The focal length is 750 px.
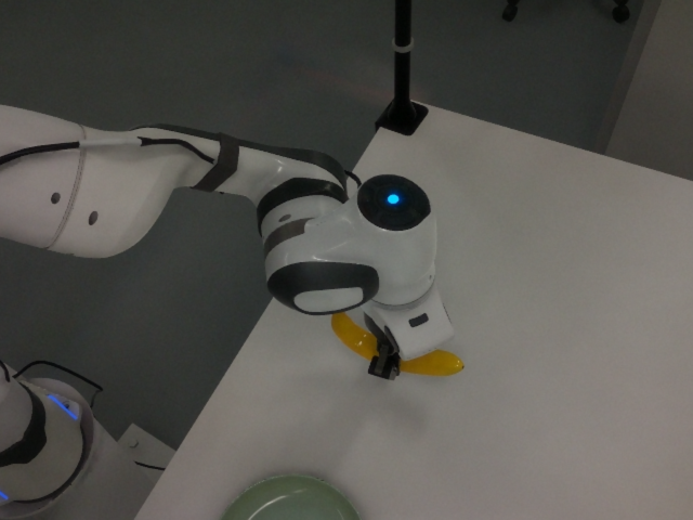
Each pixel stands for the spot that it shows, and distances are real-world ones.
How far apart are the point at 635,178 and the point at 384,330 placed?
2.019 feet

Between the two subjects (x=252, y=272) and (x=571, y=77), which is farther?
(x=571, y=77)

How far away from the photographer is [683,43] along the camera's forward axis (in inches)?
62.41

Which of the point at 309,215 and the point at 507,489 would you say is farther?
the point at 507,489

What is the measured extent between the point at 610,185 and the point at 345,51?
154.0cm

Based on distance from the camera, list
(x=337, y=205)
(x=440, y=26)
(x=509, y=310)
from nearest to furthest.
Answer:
(x=337, y=205), (x=509, y=310), (x=440, y=26)

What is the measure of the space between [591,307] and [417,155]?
38.7 centimetres

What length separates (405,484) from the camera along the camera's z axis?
96.4cm

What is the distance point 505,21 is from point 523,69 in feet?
0.818

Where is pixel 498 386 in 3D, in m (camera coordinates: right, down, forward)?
(0.209, 0.173, 1.031)

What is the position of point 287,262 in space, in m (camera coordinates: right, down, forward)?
(-0.058, 0.003, 0.727)

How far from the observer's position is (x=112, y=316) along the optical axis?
2032mm

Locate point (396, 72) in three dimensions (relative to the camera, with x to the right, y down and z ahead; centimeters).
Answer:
(8.3, -31.0, 123.4)

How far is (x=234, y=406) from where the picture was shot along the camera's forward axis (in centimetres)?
104.0

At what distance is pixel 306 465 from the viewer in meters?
0.987

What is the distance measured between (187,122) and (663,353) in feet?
5.834

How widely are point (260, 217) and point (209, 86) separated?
185.8 centimetres

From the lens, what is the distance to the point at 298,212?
0.750m

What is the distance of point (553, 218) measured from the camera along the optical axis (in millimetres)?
1183

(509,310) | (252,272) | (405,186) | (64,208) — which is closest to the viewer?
(64,208)

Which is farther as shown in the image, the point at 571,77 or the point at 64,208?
the point at 571,77

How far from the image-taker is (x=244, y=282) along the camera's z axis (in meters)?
2.065

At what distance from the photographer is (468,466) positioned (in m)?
0.972
